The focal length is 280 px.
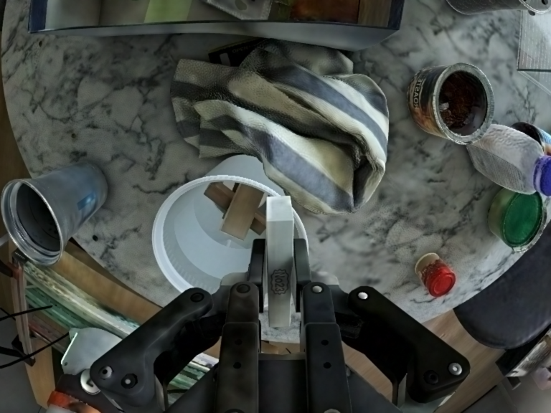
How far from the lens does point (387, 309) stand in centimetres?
9.7

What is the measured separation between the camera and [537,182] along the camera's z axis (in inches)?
7.40

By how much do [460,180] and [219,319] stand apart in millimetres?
360

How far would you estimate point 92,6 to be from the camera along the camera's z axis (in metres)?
0.21

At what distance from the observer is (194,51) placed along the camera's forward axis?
26.1cm

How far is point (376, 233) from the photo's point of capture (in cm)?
35.0

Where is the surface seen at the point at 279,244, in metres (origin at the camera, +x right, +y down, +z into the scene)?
(0.002, 0.018, 0.132)

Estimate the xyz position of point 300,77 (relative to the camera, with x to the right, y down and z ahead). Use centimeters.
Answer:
(2.0, -10.4, 20.7)

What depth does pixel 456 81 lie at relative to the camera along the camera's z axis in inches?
9.87

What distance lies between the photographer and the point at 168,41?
255 millimetres

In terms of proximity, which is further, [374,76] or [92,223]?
[92,223]

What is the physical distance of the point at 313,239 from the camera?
35.2 cm

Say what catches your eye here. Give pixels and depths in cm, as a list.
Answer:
- small red jar [421, 270]: 35.3 cm
- wooden block [278, 259]: 13.6 cm
- white bottle [491, 157]: 25.2 cm
- open container [430, 120]: 24.9 cm
- grey cup [38, 221]: 25.0 cm

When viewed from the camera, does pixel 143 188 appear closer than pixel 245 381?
No

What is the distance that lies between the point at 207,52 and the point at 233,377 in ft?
0.97

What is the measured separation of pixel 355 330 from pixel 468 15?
384 mm

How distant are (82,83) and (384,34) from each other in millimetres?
336

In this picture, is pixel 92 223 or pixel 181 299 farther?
pixel 92 223
